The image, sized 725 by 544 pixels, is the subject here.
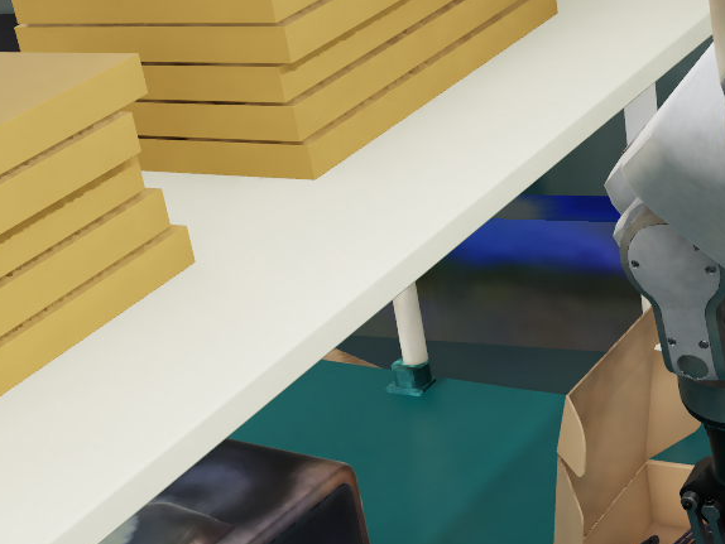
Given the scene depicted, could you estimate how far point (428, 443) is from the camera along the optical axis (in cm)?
149.5

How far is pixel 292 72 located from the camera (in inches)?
40.88

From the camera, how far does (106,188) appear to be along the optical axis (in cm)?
90.9

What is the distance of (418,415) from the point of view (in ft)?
5.072

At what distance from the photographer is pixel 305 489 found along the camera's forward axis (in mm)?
1084

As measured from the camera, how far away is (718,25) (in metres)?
0.540

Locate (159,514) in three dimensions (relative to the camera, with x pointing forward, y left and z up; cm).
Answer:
(104.9, 12.2, -14.6)

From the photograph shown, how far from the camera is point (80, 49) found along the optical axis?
1.105 meters

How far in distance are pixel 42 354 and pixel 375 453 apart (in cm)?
66.5

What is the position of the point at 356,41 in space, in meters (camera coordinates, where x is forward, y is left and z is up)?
(1.093, 0.003, 0.142)

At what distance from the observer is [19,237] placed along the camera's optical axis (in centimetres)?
85.9

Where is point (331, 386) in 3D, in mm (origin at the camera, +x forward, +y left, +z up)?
(1631, 29, -108)

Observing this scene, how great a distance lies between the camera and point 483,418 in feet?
4.987
